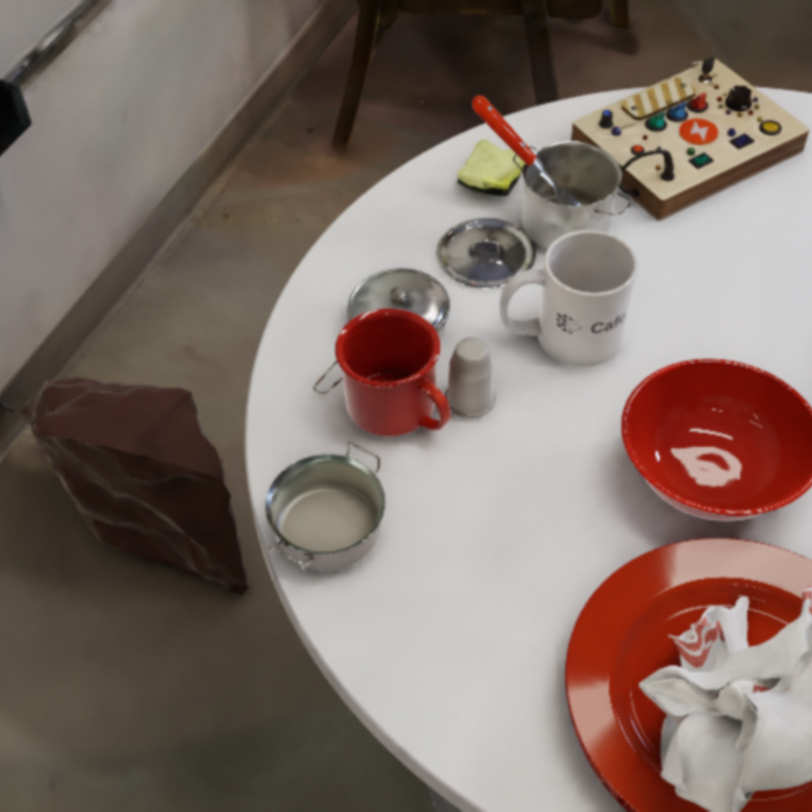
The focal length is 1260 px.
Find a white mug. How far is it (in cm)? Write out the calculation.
Location: (594, 303)
Edge pixels: (554, 359), (578, 231)
Size in the image = √((578 - 554)² + (359 - 231)²) = 130 px
Actual size ≈ 12.0 cm
Depth = focal length · actual size / size in the image = 1260 · 12.0 / 130 = 116.3 cm
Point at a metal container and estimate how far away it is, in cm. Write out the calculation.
Location: (310, 503)
Edge pixels: (265, 512), (384, 503)
Size in the image = √((384 - 265)² + (512 - 503)²) = 119 px
Actual size ≈ 10.0 cm
Depth = focal length · actual size / size in the image = 1260 · 10.0 / 119 = 105.9 cm
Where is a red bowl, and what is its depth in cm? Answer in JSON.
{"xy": [719, 423], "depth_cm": 110.7}
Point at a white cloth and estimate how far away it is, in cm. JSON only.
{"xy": [757, 695], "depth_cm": 79.9}
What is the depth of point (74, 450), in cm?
165.1
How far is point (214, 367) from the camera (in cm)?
217.3
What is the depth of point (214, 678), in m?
1.80
